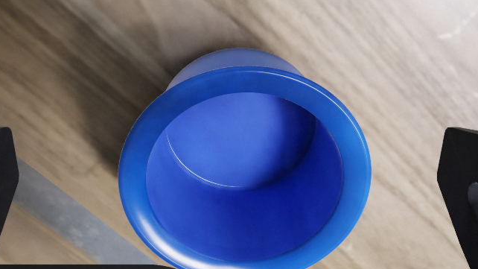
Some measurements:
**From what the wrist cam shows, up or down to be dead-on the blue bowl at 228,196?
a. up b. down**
b. down

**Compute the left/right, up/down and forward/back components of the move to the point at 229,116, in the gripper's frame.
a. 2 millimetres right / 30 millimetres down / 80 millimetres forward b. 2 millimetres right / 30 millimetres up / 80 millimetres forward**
a. 2 millimetres right / 30 millimetres down / 80 millimetres forward

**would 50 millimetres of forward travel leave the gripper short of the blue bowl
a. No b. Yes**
b. Yes

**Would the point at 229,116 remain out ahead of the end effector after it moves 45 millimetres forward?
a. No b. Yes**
b. Yes

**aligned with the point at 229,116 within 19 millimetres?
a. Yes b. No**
b. No

